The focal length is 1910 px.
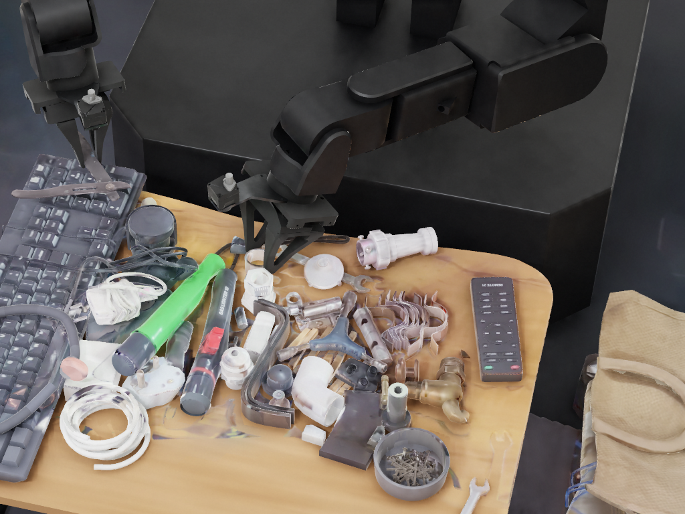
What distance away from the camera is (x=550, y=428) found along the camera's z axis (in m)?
2.204

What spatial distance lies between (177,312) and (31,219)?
218 millimetres

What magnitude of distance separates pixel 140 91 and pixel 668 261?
711mm

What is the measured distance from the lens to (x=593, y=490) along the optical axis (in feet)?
6.413

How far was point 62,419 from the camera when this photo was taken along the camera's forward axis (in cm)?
192.1

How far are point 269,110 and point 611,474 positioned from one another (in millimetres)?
607

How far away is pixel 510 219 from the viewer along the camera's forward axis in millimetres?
2183

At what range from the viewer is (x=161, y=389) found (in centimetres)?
195.5

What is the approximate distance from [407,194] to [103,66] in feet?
1.236

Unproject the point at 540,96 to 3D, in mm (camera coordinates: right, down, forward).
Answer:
(217, -176, 2088)

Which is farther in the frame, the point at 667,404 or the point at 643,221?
the point at 643,221

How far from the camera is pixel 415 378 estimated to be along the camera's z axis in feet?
6.466

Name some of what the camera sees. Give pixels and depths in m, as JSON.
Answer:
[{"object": "green flashlight", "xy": [182, 302], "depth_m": 2.016}, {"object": "grey metal bar", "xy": [380, 351], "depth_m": 1.999}, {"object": "flat dark slab", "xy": [367, 406], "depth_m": 1.958}, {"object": "dark remote control", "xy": [502, 360], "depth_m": 2.000}]

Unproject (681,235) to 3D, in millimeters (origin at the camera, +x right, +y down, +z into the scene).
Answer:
(440, -28, 2478)

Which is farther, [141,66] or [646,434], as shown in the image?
[141,66]

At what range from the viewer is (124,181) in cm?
214.7

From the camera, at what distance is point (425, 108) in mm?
2033

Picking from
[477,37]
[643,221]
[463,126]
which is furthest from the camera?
[643,221]
